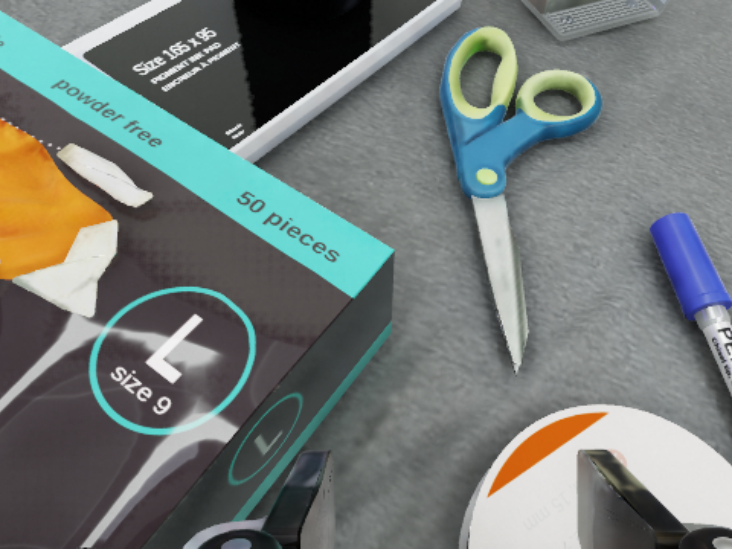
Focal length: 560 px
### Quick sanity check: the spot at pixel (67, 240) more than 8.8 cm out from the camera?
yes

### Please report the distance between the lens and the spot at pixel (647, 494). Roughly is fine.
9 cm

### Tell me how far it is between the spot at pixel (647, 494) and the spot at pixel (589, 266). Roughly is fine.
17 cm

### Can you tell how far the spot at pixel (691, 93) is from the camera? Roughly is fine.
31 cm

### With the spot at pixel (414, 313) as zero, what's the depth of the spot at pixel (629, 60)? Roughly is fine.
9 cm

